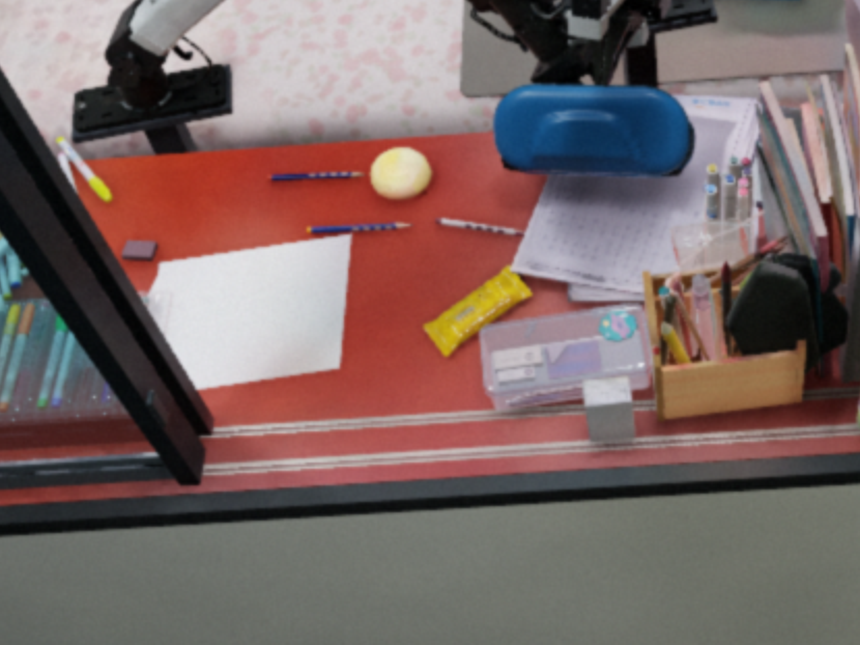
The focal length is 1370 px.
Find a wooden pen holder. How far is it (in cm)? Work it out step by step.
Position in the image: (765, 305)
Edge pixels: (649, 338), (847, 312)
Size in pixels = √((847 - 649)² + (338 - 312)²) = 200 px
Actual size ≈ 20.3 cm
Distance from the camera = focal length × actual size / size in pixels = 1370 × 20.3 / 200 = 139.1 cm
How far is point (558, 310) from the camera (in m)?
1.58
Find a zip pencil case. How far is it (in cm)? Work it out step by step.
Position in the image: (616, 135)
Edge pixels: (493, 128), (693, 132)
Size in pixels = √((693 - 493)² + (132 - 128)²) = 200 px
Actual size ≈ 23.3 cm
Distance from the camera = focal length × actual size / size in pixels = 1370 × 23.3 / 200 = 159.6 cm
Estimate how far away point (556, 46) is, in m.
1.59
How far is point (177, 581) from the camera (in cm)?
159.8
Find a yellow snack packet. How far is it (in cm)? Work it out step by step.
Position in the image: (446, 343)
Edge pixels: (433, 342), (519, 279)
Size in pixels = √((519 - 433)² + (342 - 279)²) = 107 px
Actual size ≈ 12.4 cm
Distance from the camera = focal length × actual size / size in pixels = 1370 × 12.4 / 107 = 158.8 cm
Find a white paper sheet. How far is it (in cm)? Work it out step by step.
Position in the image: (218, 314)
Edge pixels: (165, 328), (345, 301)
Size in pixels = √((345 - 165)² + (328 - 301)²) = 182 px
Actual size ≈ 21.1 cm
Distance from the camera = focal length × actual size / size in pixels = 1370 × 21.1 / 182 = 158.8 cm
